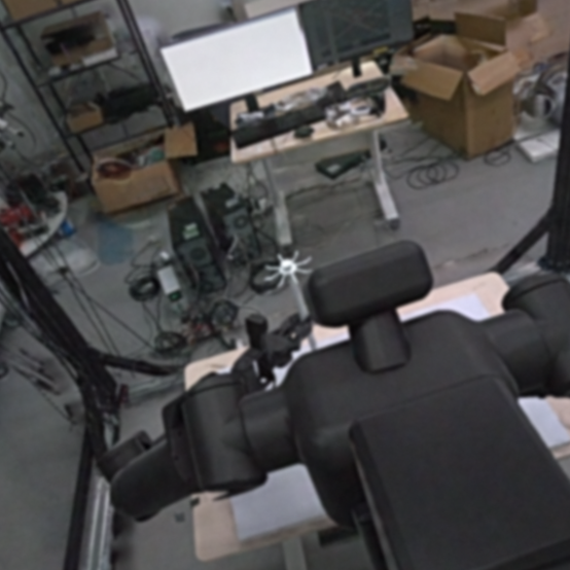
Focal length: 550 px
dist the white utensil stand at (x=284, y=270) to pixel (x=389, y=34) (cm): 178
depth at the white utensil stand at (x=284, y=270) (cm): 125
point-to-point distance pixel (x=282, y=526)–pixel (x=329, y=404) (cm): 76
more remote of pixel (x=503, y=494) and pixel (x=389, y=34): pixel (x=389, y=34)
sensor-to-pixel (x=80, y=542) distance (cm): 205
